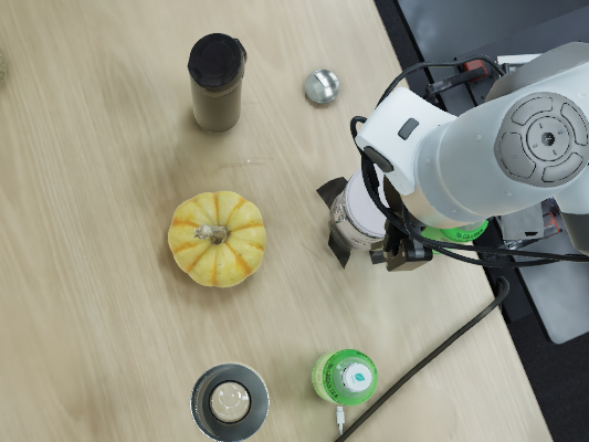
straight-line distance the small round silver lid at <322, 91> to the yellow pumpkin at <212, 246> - 274 mm
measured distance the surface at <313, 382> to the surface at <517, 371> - 281 mm
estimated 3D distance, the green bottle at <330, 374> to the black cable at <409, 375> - 187 mm
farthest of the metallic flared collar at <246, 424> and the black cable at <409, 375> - the black cable
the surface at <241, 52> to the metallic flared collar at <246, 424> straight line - 414 mm
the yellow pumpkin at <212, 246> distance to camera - 1167 mm
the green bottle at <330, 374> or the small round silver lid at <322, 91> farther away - the small round silver lid
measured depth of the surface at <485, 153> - 659 mm
